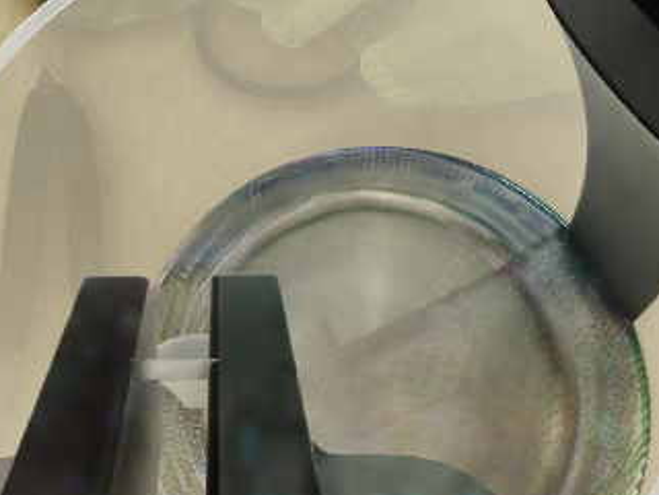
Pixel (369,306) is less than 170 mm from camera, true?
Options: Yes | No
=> No
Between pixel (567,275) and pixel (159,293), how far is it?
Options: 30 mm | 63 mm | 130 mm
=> 130 mm
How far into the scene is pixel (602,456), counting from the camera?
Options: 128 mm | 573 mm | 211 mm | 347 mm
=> 211 mm
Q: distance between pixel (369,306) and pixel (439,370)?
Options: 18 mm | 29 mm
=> 29 mm
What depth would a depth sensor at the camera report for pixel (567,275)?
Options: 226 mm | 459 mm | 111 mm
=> 226 mm
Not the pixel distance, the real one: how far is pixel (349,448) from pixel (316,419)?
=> 13 mm
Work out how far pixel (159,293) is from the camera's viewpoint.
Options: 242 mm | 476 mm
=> 242 mm
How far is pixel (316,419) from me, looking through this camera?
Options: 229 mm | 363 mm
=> 229 mm
